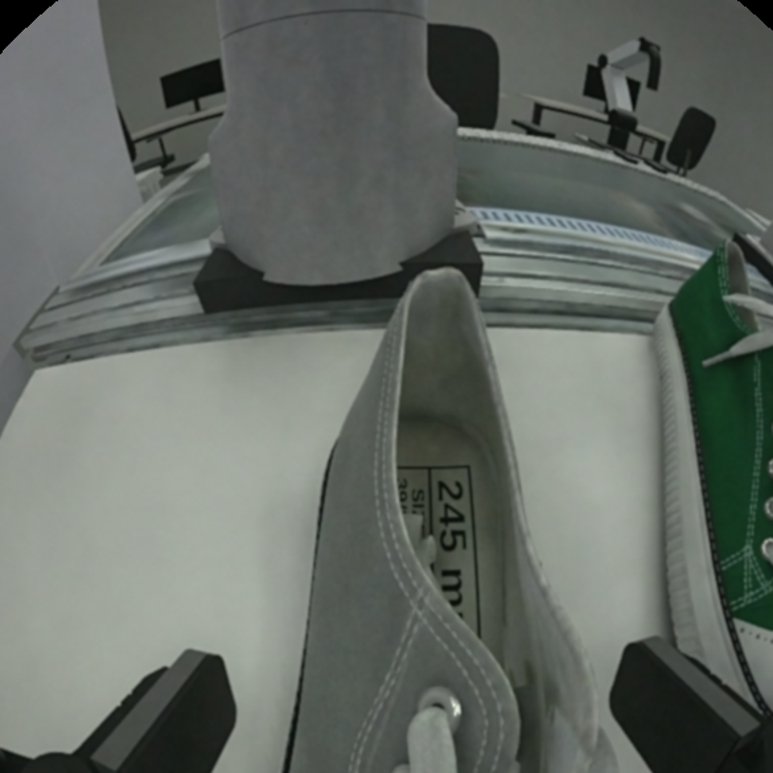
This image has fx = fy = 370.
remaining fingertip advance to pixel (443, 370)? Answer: Roughly 58 mm.
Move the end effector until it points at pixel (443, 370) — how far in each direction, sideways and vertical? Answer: Right: 9 mm / up: 72 mm.
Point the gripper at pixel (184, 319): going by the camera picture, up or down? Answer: Up.
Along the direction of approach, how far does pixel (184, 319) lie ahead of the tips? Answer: Roughly 177 mm.
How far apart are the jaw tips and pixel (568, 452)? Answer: Roughly 122 mm.
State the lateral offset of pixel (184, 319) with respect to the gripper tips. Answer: Left: 165 mm.
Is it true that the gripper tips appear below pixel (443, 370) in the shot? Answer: Yes.
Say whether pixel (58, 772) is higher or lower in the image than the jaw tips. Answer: Lower.
